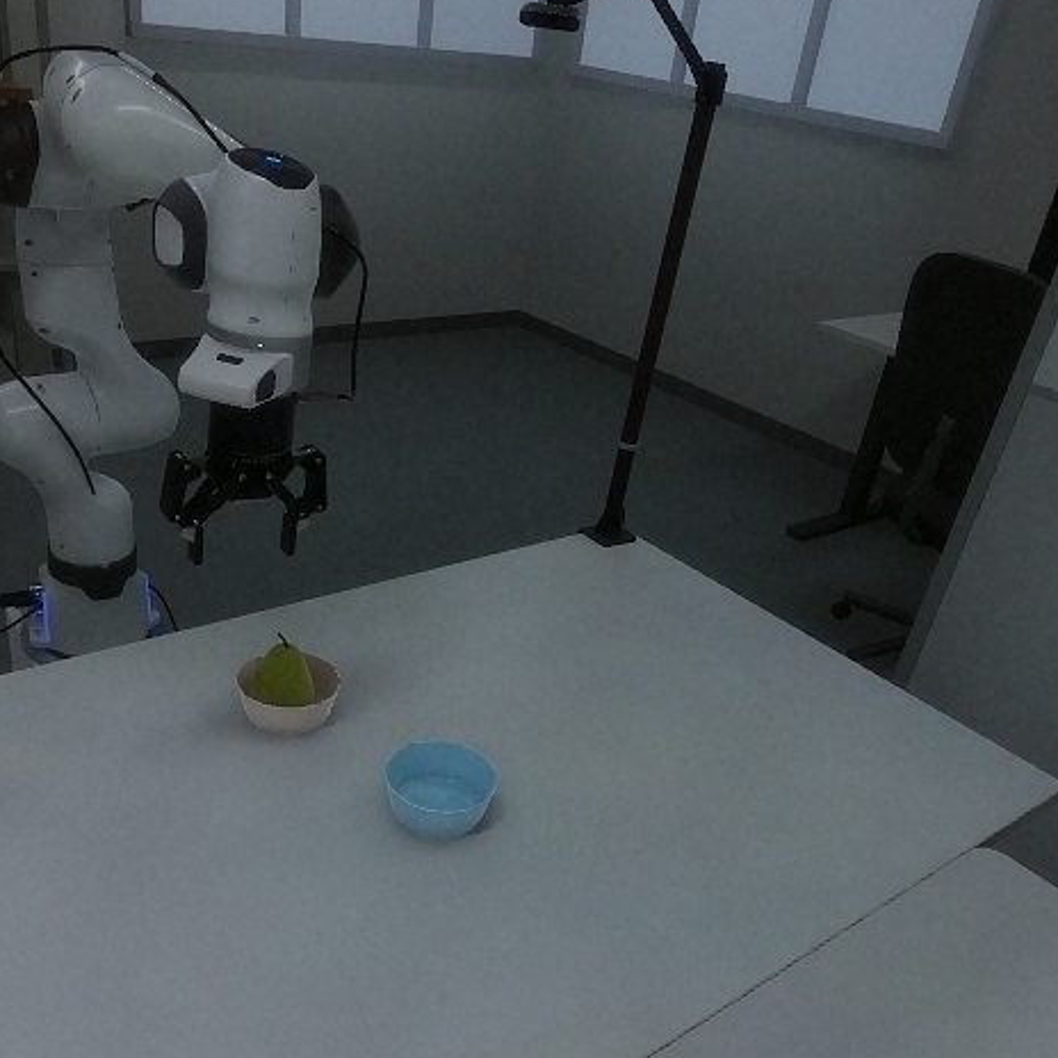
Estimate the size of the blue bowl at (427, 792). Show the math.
True span ~ 11.6 cm
Edge pixels: (387, 788), (496, 788)
Apparent span = 496 - 387 = 109 px
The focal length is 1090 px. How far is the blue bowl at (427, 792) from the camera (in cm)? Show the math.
Distance = focal length * true span / apparent span = 1090 * 11.6 / 109 = 116.0 cm
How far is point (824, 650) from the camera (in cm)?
155.6
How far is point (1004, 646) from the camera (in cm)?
188.0
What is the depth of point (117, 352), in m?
1.370
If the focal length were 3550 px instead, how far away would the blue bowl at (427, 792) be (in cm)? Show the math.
Distance = focal length * true span / apparent span = 3550 * 11.6 / 109 = 377.8 cm
